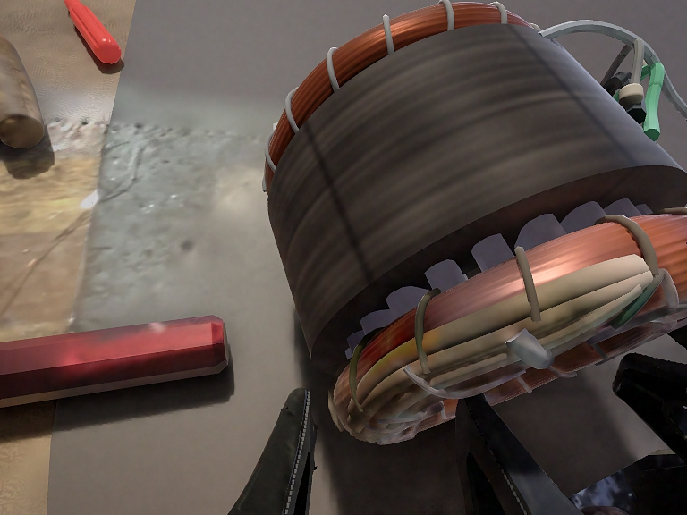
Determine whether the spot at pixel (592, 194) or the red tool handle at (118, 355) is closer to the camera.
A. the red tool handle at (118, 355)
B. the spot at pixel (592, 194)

B

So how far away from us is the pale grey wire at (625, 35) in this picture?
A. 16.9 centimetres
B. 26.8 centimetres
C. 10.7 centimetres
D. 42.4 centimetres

C

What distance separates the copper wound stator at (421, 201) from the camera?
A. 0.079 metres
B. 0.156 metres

A

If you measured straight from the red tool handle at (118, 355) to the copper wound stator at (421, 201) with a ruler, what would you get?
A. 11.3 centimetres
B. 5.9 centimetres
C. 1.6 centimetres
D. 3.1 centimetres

A

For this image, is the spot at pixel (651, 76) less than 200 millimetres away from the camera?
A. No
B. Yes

B

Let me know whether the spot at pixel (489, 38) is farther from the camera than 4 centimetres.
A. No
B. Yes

B

